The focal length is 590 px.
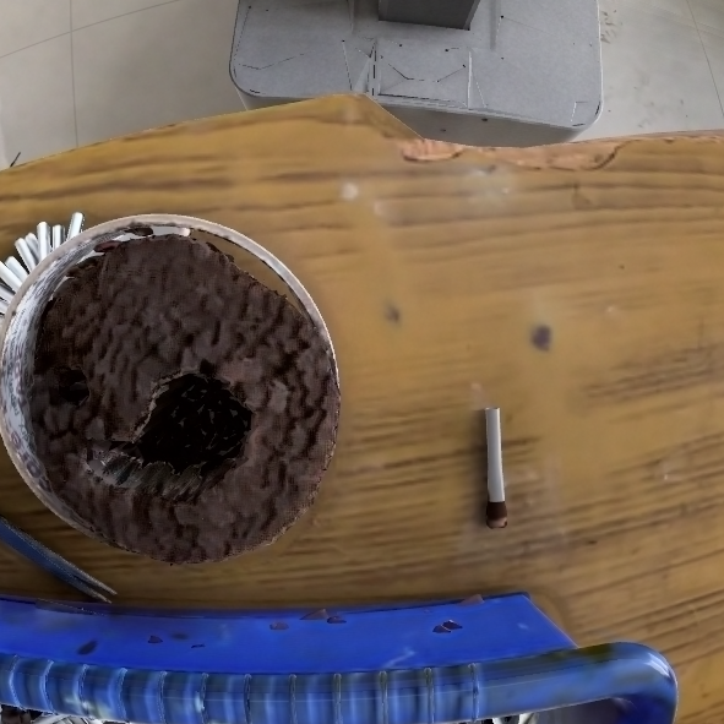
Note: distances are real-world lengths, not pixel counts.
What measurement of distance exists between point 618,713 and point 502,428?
0.085 m

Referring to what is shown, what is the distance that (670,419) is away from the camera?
0.547ft

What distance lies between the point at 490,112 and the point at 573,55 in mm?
156

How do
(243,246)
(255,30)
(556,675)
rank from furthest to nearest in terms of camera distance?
1. (255,30)
2. (243,246)
3. (556,675)

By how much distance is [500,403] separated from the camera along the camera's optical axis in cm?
16.5

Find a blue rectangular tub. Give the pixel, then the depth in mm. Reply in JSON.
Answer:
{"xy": [598, 692], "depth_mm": 97}

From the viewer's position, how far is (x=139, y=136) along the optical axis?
0.156m

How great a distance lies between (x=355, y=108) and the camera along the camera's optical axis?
0.157 meters

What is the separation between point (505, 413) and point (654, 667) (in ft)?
0.275

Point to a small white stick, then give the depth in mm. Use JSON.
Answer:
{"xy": [497, 504], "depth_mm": 163}

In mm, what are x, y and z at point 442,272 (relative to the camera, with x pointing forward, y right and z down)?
(162, 22, -25)

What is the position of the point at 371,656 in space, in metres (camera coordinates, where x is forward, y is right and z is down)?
(0.130, 0.003, 0.071)

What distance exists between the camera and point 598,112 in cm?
69.9

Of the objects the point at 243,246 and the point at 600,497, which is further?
the point at 600,497

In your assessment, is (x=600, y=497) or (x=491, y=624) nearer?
(x=491, y=624)

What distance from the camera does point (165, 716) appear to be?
0.095 meters

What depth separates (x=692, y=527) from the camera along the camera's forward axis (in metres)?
0.170

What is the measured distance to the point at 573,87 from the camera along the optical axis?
2.284 feet

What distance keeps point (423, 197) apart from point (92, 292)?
0.091 meters
